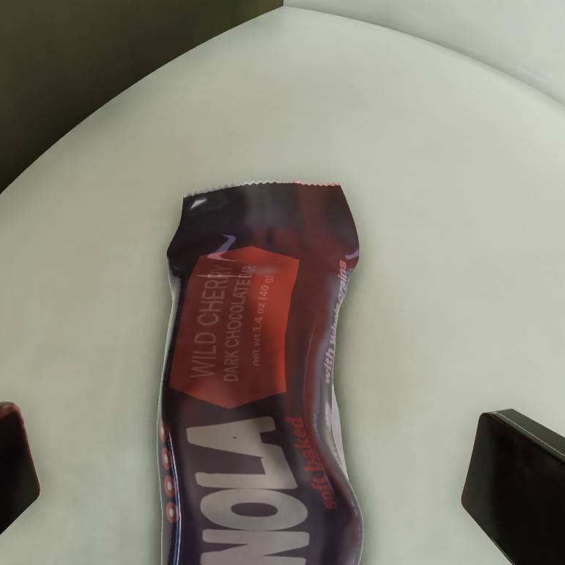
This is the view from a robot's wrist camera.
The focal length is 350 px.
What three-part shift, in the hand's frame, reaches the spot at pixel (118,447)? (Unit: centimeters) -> left: 3.6, down: 1.0, forward: 1.2
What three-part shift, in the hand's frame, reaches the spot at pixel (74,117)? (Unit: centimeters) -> left: 9.7, up: 11.8, forward: 8.5
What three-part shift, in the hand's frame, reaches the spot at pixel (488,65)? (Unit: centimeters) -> right: 18.9, up: 21.2, forward: 15.1
